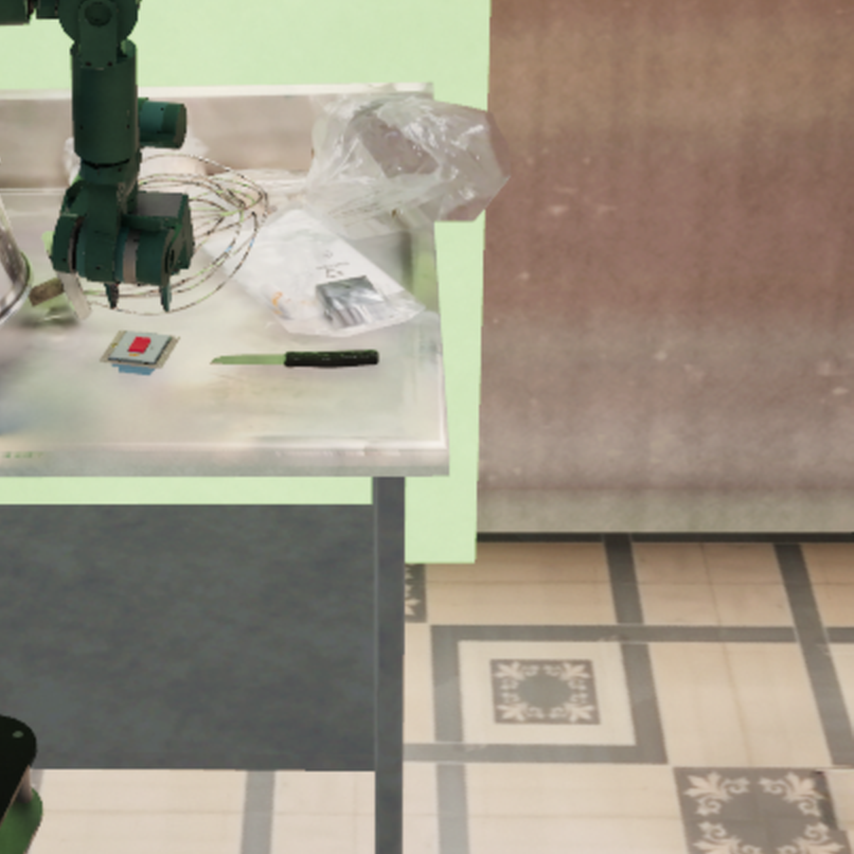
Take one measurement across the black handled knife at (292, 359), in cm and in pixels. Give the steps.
Physical size ~ 20.8 cm
Opposite edges: (214, 359), (378, 359)
Size in the image = 378 - 214 = 164 px
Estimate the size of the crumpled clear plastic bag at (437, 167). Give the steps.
Physical size ~ 28.1 cm
Opposite edges: (309, 167), (510, 167)
Size in the image = 510 - 309 = 201 px
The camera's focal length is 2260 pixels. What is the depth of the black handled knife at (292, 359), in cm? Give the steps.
Distance = focal length * physical size / size in the image = 2260 * 20.8 / 164 = 286.6 cm
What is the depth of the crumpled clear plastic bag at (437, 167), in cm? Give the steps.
Distance = focal length * physical size / size in the image = 2260 * 28.1 / 201 = 316.0 cm
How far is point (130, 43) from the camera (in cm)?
224.4
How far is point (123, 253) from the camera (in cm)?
234.0
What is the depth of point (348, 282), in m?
2.968
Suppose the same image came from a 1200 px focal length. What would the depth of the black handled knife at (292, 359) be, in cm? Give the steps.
Distance = focal length * physical size / size in the image = 1200 * 20.8 / 164 = 152.2 cm
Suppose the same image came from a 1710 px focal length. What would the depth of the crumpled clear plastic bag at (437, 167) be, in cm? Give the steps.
Distance = focal length * physical size / size in the image = 1710 * 28.1 / 201 = 239.1 cm
